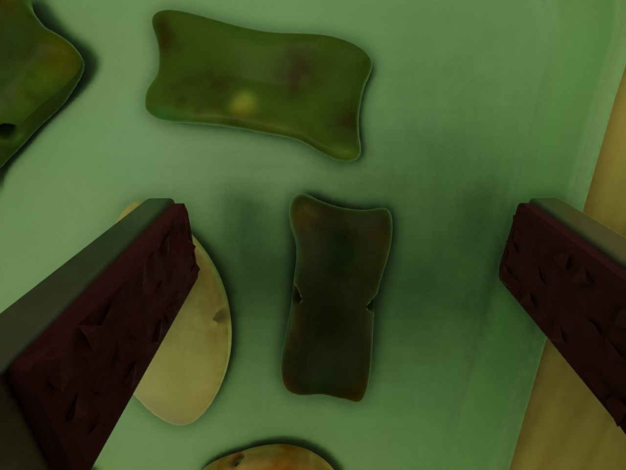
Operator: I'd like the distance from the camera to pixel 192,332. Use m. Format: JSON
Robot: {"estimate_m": 0.095}
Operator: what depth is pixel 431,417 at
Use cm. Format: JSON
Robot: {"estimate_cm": 10.8}
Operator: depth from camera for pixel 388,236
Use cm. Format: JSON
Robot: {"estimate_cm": 8.9}
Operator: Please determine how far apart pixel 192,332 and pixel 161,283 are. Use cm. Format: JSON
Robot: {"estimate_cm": 4.4}
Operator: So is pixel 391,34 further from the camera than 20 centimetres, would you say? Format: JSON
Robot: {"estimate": false}
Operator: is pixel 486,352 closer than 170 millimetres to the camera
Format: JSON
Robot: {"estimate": true}
